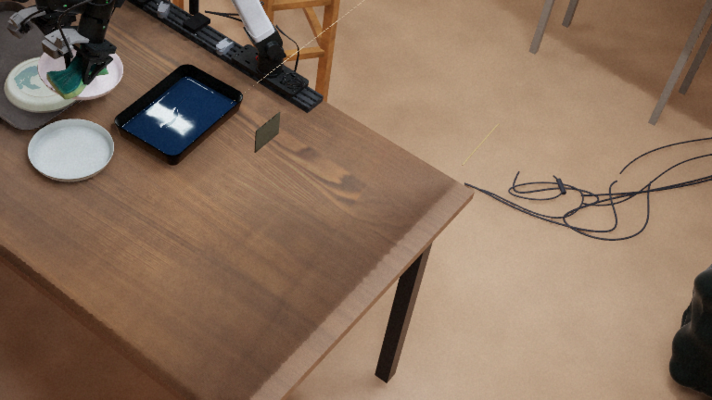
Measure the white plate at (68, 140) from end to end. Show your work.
Real span: about 18.5 cm
Edge pixels: (27, 150), (114, 150)
Span in pixels = 114 - 27 = 87 px
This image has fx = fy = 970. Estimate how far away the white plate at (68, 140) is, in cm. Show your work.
Distance = focal length * real span / span in pixels = 970 * 18.5 / 87 = 206.3 cm
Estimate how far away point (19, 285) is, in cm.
283.6
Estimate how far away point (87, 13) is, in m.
1.977
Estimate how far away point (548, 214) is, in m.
3.267
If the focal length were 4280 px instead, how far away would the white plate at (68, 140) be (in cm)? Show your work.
Distance = focal length * real span / span in pixels = 4280 * 18.5 / 87 = 910.1 cm
